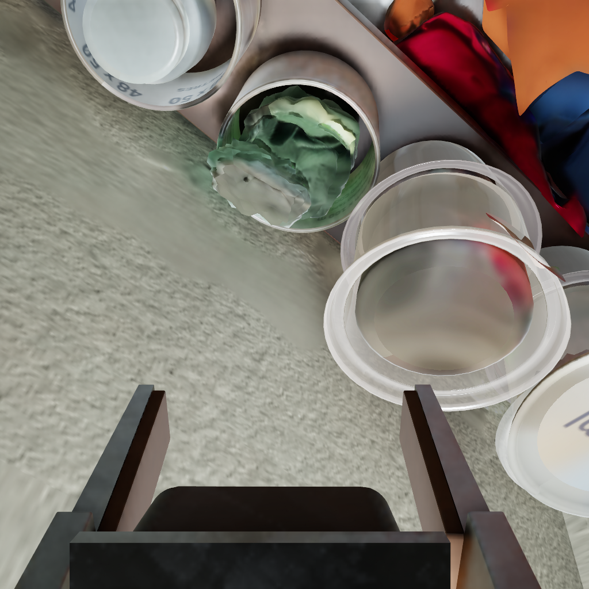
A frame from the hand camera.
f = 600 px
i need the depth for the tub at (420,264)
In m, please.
0.264

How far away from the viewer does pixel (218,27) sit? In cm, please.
31.4

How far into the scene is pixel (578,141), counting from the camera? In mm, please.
341

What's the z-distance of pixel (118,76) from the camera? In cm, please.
25.6

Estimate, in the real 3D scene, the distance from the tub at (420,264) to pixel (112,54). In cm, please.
15.7

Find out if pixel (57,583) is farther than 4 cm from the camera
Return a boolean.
True

